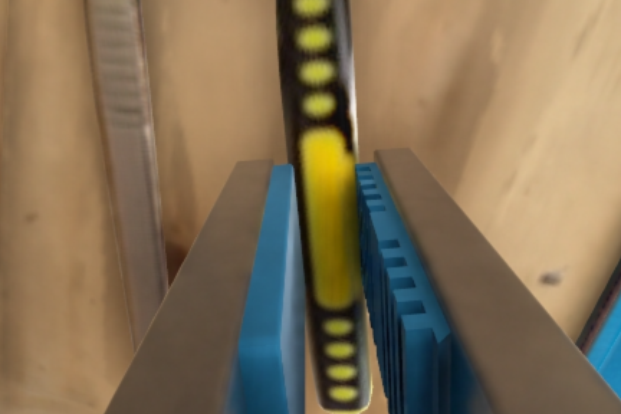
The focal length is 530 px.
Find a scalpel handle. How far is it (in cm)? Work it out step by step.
Position in the image: (143, 232)
Edge pixels: (97, 122), (152, 116)
Apparent span = √((152 − 97)² + (122 − 116)²) = 55 px
Physical span ≈ 1.1 cm
Distance = focal length × physical span / apparent span = 530 × 1.1 / 55 = 10.6 cm
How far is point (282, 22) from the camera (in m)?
0.073
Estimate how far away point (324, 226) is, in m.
0.083
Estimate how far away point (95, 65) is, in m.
0.103
